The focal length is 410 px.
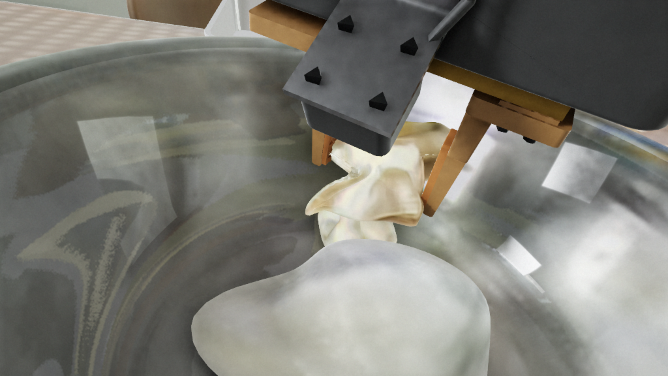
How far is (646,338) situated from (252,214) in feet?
0.540

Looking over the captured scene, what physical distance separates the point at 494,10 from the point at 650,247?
4.61 inches

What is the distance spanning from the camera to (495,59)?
0.102 m

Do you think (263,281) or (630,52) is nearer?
(630,52)

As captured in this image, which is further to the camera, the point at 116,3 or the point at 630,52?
the point at 116,3

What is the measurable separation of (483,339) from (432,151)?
0.250 feet

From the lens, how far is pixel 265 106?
19.7 centimetres

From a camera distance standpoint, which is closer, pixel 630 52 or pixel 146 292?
pixel 630 52

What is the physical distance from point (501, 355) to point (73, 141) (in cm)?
17.6

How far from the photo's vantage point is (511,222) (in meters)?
0.197

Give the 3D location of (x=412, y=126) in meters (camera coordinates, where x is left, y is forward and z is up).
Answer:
(-0.034, 0.179, 0.026)

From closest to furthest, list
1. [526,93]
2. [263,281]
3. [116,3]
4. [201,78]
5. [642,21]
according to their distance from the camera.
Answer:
[642,21]
[526,93]
[263,281]
[201,78]
[116,3]

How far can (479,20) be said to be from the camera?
9.8cm

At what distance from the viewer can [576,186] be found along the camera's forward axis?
0.587ft

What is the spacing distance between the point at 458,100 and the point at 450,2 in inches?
4.58

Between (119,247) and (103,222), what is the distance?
1.1 cm

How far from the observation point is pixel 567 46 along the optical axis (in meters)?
0.093

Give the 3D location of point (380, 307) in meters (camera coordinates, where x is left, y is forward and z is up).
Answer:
(-0.013, 0.115, -0.033)

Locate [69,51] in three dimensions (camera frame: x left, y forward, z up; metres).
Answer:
(0.091, 0.143, 0.047)

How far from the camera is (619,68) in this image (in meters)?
0.091

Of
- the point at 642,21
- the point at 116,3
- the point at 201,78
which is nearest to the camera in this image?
the point at 642,21

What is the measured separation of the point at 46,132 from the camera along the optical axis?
0.126 meters

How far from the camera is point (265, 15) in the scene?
0.133 metres
